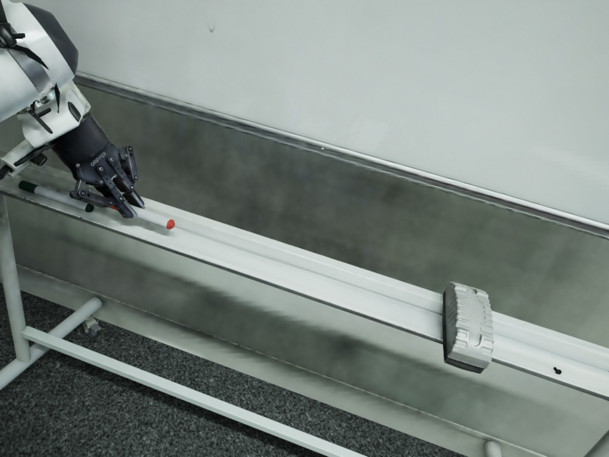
- Would you say the green capped marker at (43, 191) or point (449, 216) is farther from the camera?
= point (449, 216)
- Estimate the real-world distance between the green capped marker at (43, 191) and the red capped marker at (163, 223). [centimeters] A rough figure will do. Leave out the unit.
= 24
- Work out whether point (358, 65) or the red capped marker at (163, 223) is the more distant one.
= red capped marker at (163, 223)
